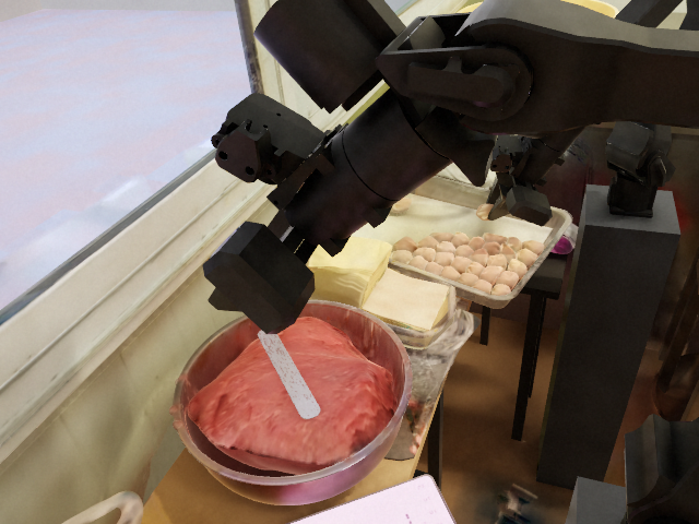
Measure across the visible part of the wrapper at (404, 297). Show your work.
Physical size ≈ 9.2 cm
Edge pixels: (373, 289), (439, 308)
Size in the image = √((439 − 373)² + (308 − 289)²) = 69 px
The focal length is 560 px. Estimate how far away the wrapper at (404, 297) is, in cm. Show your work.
Distance from the camera = focal length × physical size / size in the image = 560 × 9.2 / 69 = 74.7 cm
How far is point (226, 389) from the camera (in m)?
0.571
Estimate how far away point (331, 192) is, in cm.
34.6
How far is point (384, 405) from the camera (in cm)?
55.7
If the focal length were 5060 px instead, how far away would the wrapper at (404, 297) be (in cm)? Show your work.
Distance from the camera = focal length × physical size / size in the image = 5060 × 9.2 / 69 = 674.7 cm
